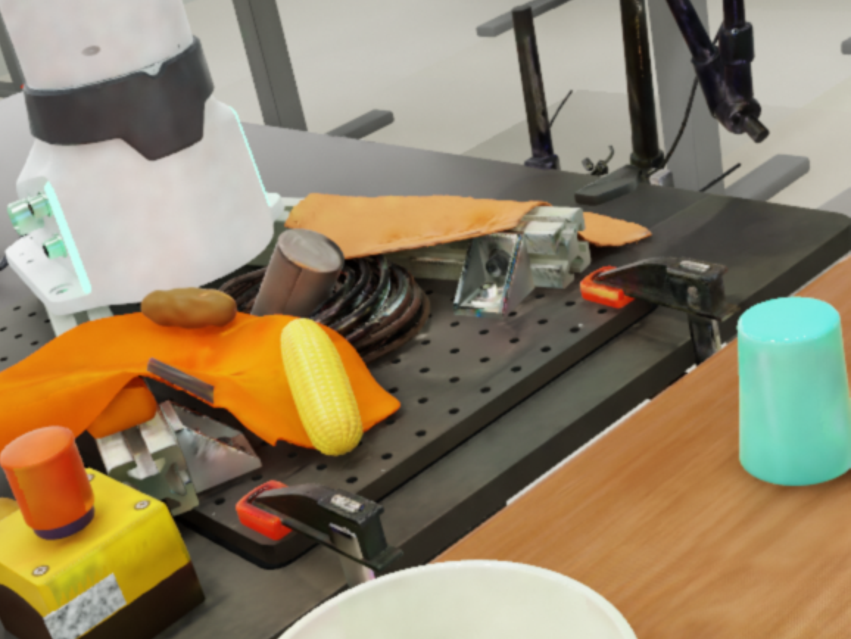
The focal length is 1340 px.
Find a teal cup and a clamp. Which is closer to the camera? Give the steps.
Teal cup: at (811, 445), depth ≈ 54.3 cm
Clamp: at (683, 274), depth ≈ 74.7 cm
Depths: 54.3 < 74.7
Closer to the camera: teal cup
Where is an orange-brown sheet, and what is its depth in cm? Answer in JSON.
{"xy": [402, 220], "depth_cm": 87.4}
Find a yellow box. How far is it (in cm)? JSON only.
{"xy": [122, 570], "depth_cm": 61.9}
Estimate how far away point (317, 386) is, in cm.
71.5
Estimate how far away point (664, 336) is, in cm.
78.5
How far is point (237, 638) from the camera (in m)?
0.62
